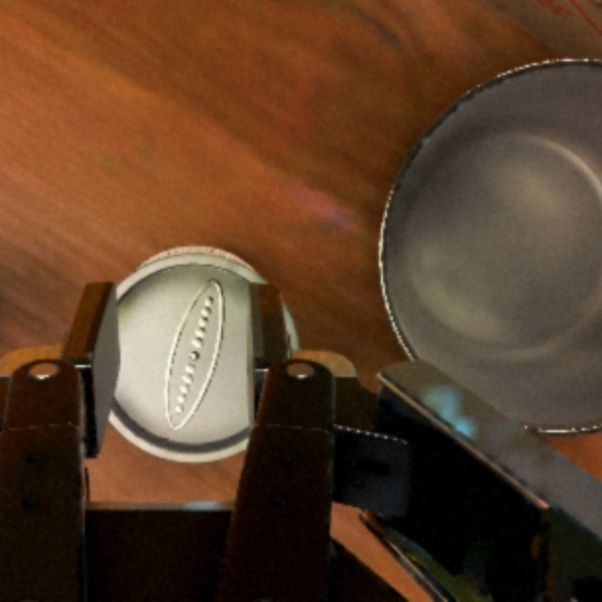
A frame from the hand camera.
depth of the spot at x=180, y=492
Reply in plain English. Approximately 11.8 inches.
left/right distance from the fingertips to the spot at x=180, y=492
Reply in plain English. That's 0.2 inches left.
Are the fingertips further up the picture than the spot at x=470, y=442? Yes.
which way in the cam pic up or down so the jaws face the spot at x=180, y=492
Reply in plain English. Should be down.
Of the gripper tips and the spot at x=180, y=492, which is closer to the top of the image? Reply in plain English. The gripper tips are closer to the top edge than the spot at x=180, y=492.
